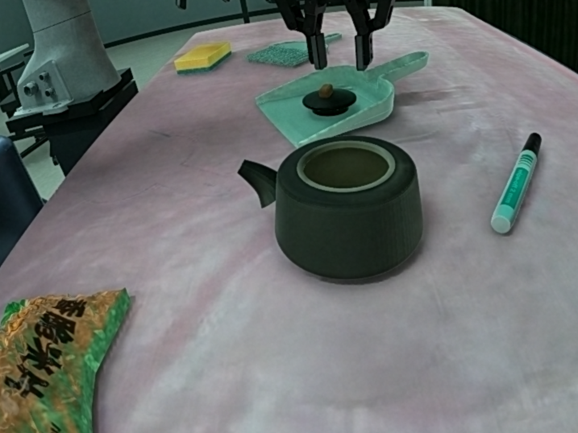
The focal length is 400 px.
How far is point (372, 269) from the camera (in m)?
0.22
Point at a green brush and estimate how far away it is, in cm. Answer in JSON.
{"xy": [281, 51], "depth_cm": 64.4}
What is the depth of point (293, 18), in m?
0.38
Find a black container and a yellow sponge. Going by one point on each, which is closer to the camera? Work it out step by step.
Black container: pixel (321, 219), depth ≈ 21.1 cm
Yellow sponge: pixel (200, 59), depth ≈ 64.2 cm
Compare the depths: 21.1 < 64.2
Answer: black container
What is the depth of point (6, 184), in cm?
53.5
